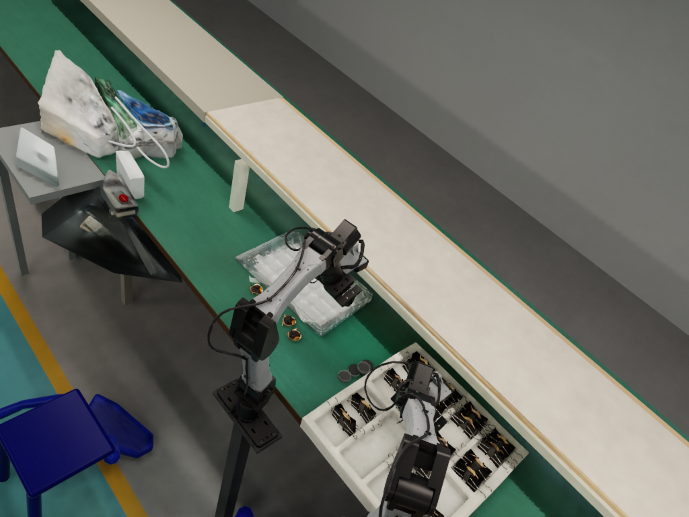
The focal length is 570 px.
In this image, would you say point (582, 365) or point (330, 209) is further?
point (330, 209)

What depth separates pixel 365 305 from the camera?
1.892 m

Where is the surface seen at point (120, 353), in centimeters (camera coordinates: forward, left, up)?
(238.2, 94.3, -39.7)

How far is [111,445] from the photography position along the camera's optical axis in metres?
1.771

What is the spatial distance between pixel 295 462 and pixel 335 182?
111.2 centimetres

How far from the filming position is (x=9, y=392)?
2151mm

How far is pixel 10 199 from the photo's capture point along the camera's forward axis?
225.9cm

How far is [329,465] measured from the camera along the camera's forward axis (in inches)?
88.41

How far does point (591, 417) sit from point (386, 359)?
0.593 metres

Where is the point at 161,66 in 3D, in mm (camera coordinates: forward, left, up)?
(2192, 707, 743)

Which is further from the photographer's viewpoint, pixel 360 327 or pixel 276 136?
pixel 276 136

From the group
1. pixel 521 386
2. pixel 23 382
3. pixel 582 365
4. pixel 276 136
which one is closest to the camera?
pixel 521 386

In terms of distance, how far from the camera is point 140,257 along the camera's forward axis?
1883 mm

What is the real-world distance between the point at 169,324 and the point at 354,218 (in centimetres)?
118.1

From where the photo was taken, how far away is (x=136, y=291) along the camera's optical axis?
2.633m

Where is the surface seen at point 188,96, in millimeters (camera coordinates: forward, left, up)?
(2084, 576, 595)

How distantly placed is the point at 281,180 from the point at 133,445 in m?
1.122

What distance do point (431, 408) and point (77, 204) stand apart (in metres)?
1.490

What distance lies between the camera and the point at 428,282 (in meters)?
1.669

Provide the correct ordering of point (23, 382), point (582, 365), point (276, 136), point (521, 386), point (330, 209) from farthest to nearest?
1. point (23, 382)
2. point (276, 136)
3. point (330, 209)
4. point (582, 365)
5. point (521, 386)

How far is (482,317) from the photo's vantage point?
1.617 metres

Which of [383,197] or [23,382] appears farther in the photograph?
[23,382]

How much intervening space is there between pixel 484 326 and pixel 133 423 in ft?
4.518
